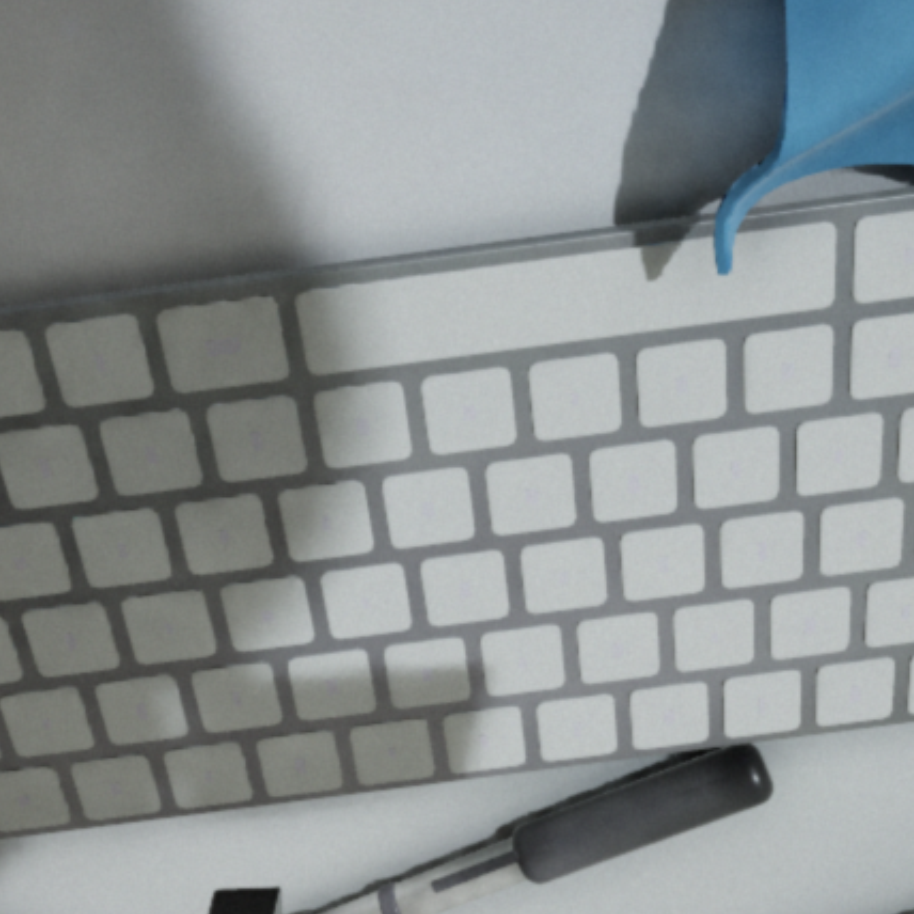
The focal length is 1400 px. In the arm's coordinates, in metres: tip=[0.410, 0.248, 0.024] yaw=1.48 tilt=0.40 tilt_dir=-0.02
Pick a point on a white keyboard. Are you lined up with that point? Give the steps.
White keyboard: at (368, 517)
Going straight down, the gripper lands at: (536, 474)
Gap right in the image ≈ -0.031 m
Gap up in the image ≈ -0.009 m
Image right, in the arm's axes = (cos(yaw), sin(yaw)) = (cos(1.48), sin(1.48)) = (0.091, 0.996)
Image up, in the arm's axes = (-sin(yaw), cos(yaw)) = (-0.996, 0.091)
Move = gap right * image right + gap up * image up = -0.031 * (0.091, 0.996) + (-0.009) * (-0.996, 0.091) = (0.006, -0.032) m
Target = tip + move = (0.410, 0.248) + (0.006, -0.032) = (0.416, 0.216) m
Distance to move = sqrt(0.006^2 + (-0.032)^2) = 0.033 m
Lined up (within 0.02 m)? 0.033 >= 0.02, so no
